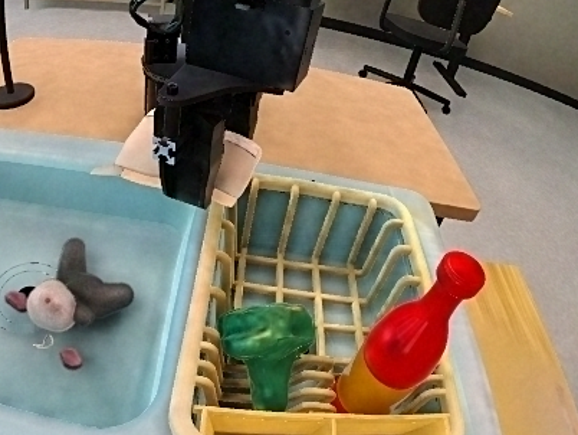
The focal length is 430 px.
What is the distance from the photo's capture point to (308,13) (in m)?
0.152

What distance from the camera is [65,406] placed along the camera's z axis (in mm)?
194

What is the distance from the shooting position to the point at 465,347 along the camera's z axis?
0.214m

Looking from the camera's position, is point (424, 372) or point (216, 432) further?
point (216, 432)

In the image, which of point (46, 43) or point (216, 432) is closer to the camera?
point (216, 432)

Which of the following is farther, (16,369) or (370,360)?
(16,369)

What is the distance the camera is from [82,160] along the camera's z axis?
0.266m

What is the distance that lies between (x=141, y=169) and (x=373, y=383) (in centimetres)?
14.6

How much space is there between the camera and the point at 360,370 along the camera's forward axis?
179 millimetres

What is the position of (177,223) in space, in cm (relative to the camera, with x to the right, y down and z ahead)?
(-7.9, 0.4, 29.9)

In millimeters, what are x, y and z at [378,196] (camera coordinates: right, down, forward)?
(61, -14, 288)

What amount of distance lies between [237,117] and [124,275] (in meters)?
0.132

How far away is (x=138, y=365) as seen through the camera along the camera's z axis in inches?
8.87

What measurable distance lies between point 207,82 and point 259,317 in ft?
0.338

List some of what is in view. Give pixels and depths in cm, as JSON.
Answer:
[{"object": "green broccoli toy", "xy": [294, 332], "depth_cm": 19.6}, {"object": "gray plush mouse", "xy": [75, 303], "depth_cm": 21.5}]

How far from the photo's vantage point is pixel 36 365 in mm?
207

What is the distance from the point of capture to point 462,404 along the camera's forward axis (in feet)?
0.611

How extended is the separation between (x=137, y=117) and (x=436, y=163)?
0.424 metres
